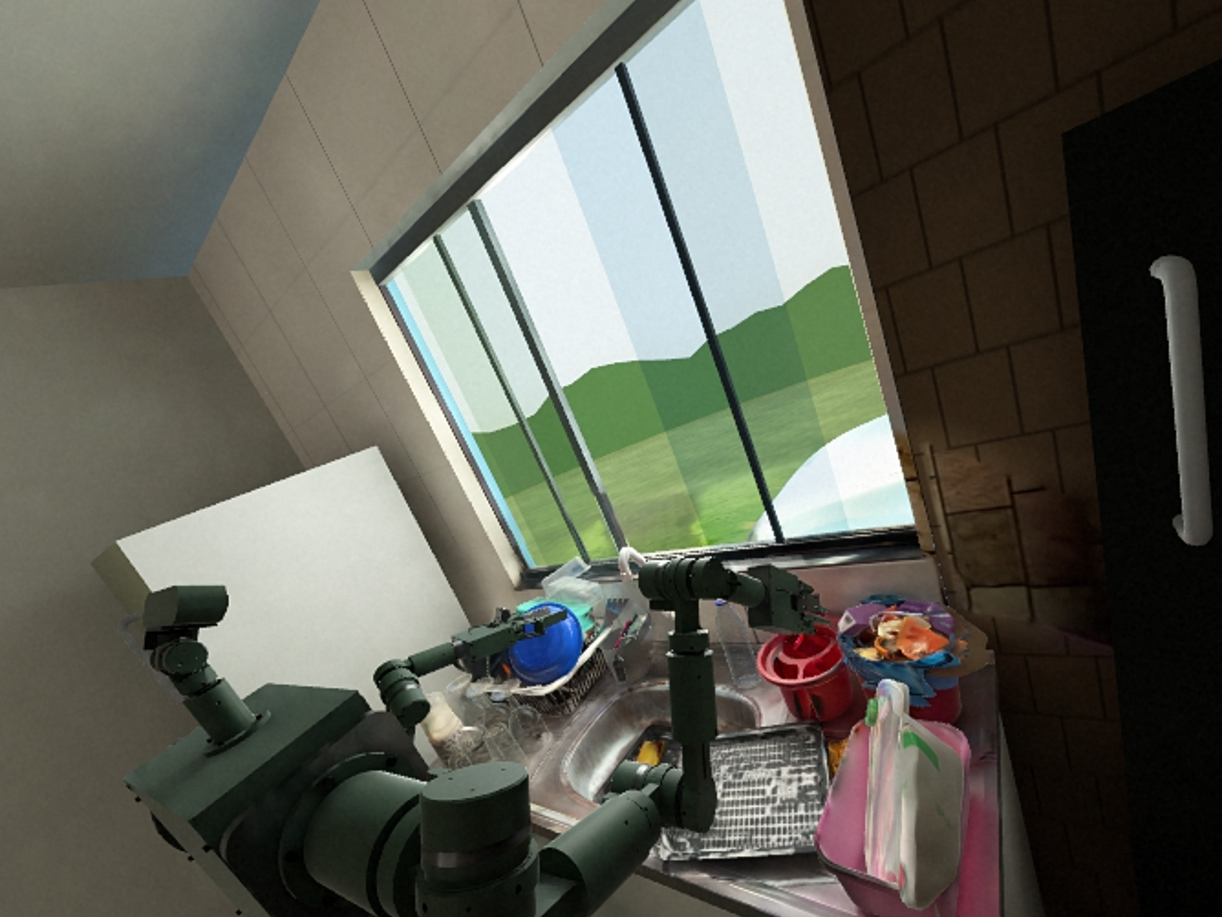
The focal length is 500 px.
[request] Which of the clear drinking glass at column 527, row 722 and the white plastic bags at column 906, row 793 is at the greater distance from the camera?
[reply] clear drinking glass
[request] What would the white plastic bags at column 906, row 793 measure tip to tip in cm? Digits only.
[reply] 19.6
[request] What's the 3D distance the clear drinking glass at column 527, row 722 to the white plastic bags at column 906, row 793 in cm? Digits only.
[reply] 84.9
